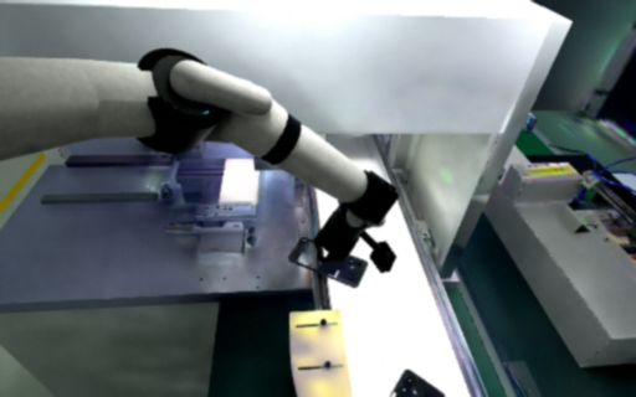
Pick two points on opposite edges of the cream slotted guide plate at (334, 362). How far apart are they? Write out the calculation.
Actual size ≈ 9.8 cm
Edges: (290, 358), (345, 350)
Size in the image = √((345 - 290)² + (358 - 350)²) = 56 px
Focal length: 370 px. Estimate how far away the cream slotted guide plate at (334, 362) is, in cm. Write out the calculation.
Distance from the camera = focal length · actual size / size in the image = 370 · 9.8 / 56 = 64.8 cm
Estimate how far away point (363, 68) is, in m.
0.531
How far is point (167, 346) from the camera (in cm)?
100.4
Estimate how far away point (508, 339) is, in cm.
82.1
